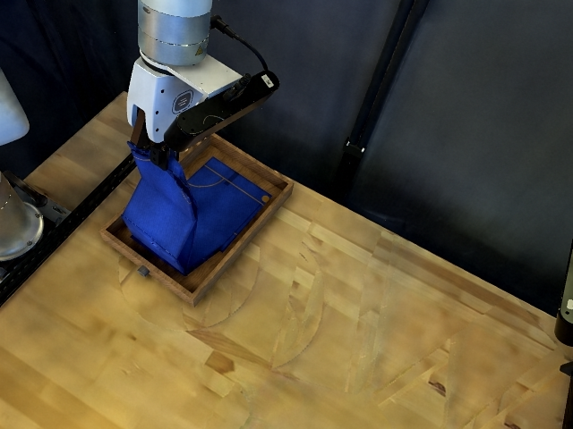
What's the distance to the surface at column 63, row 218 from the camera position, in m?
~0.836 meters
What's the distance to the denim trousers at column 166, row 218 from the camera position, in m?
~0.734 meters
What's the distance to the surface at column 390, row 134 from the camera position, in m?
~1.005 meters
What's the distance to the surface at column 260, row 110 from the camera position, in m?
~1.134 meters
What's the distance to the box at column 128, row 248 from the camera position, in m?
~0.785 meters
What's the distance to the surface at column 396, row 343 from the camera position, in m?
~0.793 meters
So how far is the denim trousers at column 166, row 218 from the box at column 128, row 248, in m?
~0.109 meters
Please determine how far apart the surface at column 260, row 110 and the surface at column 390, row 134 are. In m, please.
~0.337 meters
